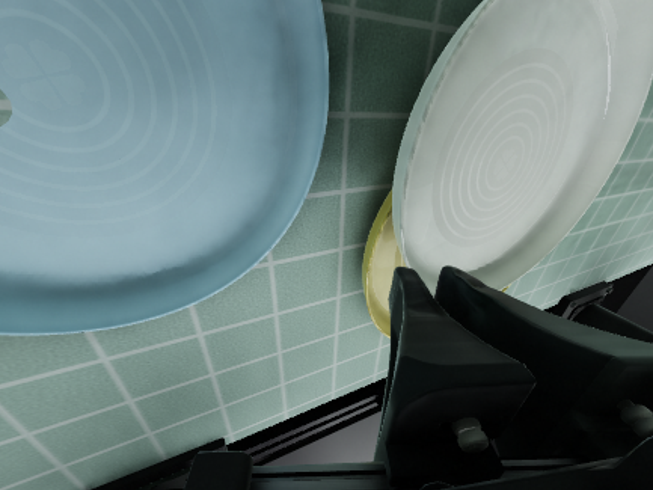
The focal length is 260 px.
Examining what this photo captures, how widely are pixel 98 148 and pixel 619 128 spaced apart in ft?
0.96

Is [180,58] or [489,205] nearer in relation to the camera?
[180,58]

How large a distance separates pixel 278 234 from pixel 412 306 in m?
0.07

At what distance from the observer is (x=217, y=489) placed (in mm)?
44

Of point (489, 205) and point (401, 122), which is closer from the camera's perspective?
point (401, 122)

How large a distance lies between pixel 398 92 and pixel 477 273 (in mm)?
143

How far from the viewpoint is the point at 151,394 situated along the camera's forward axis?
0.16 meters

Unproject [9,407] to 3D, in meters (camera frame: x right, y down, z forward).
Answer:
(-0.160, 0.083, 0.130)

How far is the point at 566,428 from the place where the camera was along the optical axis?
58 millimetres

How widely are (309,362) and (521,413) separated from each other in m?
0.16

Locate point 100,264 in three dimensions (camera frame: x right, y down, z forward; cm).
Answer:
(-10.0, 0.9, 11.7)

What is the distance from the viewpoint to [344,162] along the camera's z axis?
0.490ft

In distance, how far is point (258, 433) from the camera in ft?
0.98

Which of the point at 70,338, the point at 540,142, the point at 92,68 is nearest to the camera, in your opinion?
the point at 92,68

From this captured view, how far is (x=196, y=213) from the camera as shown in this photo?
0.12 metres

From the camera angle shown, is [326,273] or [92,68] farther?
[326,273]

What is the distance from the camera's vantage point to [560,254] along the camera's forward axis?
0.32 meters

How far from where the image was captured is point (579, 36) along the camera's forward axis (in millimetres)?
146

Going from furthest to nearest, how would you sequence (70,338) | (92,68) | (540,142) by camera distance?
(540,142)
(70,338)
(92,68)

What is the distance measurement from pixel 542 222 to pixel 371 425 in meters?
0.34

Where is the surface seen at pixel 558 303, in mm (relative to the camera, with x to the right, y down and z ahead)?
(349, 90, 387)

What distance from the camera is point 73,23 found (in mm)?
87

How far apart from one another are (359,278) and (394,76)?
0.12 m
